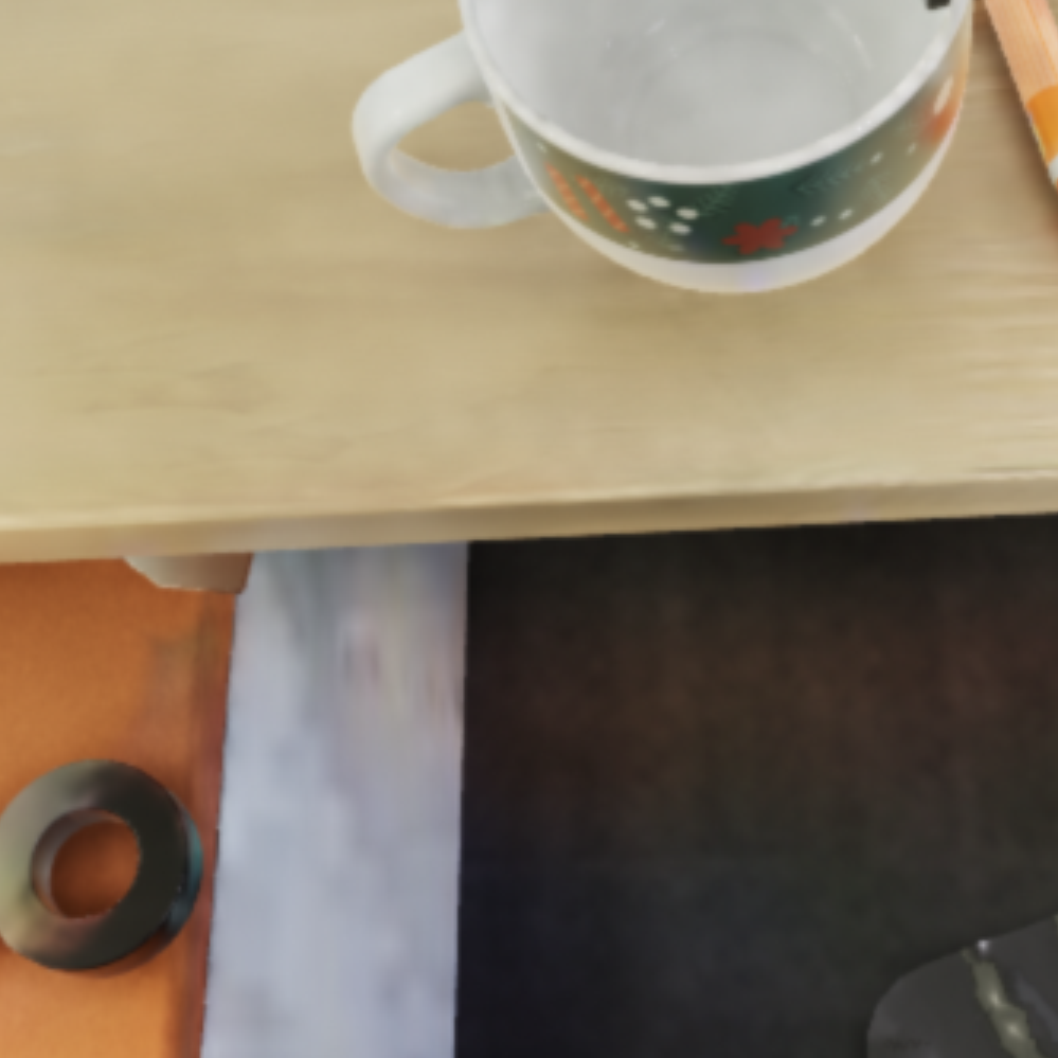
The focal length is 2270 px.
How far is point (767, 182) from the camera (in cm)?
49.8
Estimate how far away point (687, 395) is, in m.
0.606
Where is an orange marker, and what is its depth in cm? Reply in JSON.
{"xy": [1024, 30], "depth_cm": 62.5}
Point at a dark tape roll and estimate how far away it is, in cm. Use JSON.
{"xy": [179, 862], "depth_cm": 70.4}
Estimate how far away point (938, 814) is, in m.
1.260
